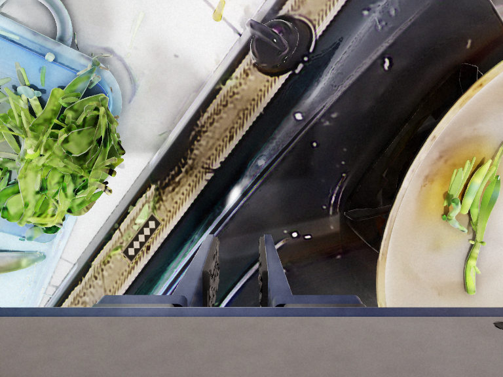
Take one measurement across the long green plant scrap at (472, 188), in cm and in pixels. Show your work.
True size ≈ 5.1 cm
Edge pixels: (461, 213), (484, 163)
Size in pixels = √((484 − 461)² + (213 − 163)²) = 55 px
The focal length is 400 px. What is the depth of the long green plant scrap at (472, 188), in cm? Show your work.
Distance = focal length × true size / size in pixels = 400 × 5.1 / 55 = 37.1 cm
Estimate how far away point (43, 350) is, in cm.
8.5
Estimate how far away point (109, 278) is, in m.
0.365
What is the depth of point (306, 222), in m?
0.359
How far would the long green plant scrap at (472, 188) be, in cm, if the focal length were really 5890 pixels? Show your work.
Distance = focal length × true size / size in pixels = 5890 × 5.1 / 55 = 546.2 cm
